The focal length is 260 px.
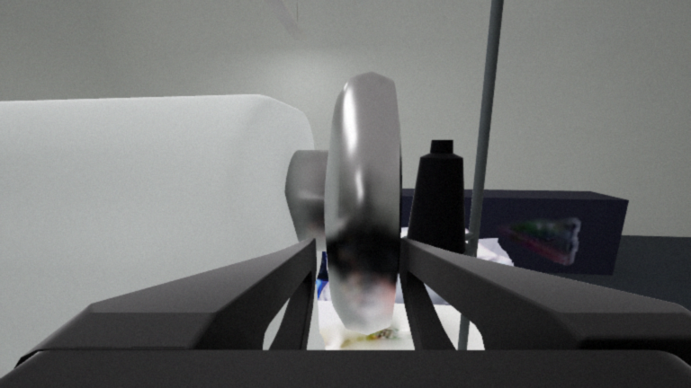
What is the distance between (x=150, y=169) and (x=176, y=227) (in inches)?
0.94

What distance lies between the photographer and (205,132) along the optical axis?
0.321 feet

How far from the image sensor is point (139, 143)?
99 millimetres

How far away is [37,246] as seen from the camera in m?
0.099

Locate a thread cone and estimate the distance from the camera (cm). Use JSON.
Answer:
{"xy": [439, 203], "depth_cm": 29.3}

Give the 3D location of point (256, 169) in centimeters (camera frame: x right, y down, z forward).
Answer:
(-3.5, -1.0, 10.3)

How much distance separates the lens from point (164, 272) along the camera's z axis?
0.095 metres

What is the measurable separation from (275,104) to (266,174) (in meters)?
0.035

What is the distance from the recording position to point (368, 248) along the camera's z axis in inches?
3.43

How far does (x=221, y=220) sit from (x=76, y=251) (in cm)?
5.6

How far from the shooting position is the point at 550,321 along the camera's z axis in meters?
0.032

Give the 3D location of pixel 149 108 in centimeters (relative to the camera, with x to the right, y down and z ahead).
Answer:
(-8.1, -3.6, 10.9)

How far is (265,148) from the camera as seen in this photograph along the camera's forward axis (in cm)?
11.2

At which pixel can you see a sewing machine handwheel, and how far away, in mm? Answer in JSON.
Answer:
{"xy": [349, 221], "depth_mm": 88}

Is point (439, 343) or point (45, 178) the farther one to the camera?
point (45, 178)

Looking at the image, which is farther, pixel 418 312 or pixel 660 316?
pixel 418 312

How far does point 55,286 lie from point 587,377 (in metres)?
0.152

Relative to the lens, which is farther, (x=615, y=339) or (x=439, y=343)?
(x=439, y=343)

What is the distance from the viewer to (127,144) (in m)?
0.100
